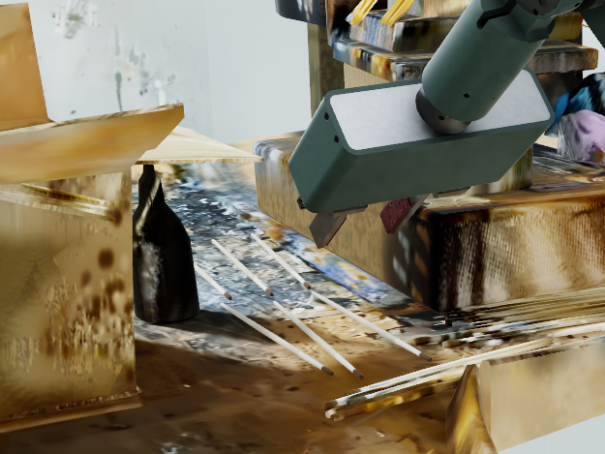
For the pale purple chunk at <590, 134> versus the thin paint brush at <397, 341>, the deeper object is the pale purple chunk.
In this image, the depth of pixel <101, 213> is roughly 39.2 inches.
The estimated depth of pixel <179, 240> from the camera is 47.0 inches.
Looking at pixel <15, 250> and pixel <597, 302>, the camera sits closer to pixel <15, 250>.
